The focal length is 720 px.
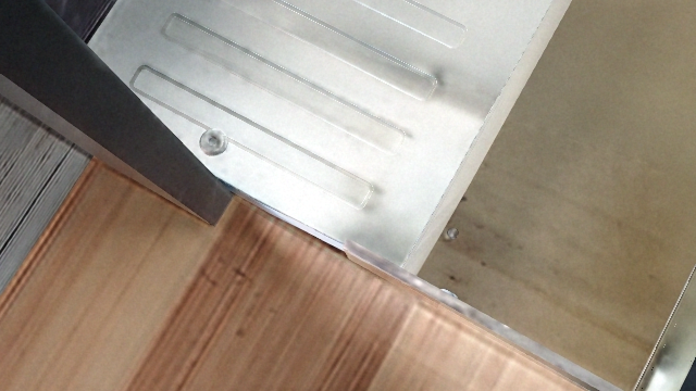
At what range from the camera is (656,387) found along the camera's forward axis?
26.6cm

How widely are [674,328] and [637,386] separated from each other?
1.02 inches

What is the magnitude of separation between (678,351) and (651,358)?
0.01 metres

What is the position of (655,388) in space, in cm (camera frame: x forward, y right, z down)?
(26.6, 11.3, 7.1)

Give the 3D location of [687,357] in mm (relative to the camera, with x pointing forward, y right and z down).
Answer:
(268, 126, 60)

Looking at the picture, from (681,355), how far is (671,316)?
1.5 centimetres

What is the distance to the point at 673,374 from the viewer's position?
0.27m

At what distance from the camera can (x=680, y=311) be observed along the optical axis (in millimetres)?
272

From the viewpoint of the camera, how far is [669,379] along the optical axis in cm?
26.7

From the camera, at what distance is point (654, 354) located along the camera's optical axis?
0.883 ft

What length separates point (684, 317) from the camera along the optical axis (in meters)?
0.27

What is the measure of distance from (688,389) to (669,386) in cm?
47.0

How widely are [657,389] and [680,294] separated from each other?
37 millimetres

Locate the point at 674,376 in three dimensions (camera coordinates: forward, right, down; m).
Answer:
(0.267, 0.121, 0.067)

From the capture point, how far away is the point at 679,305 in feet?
0.89

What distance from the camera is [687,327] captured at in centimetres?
27.0

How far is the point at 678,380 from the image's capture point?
10.48 inches
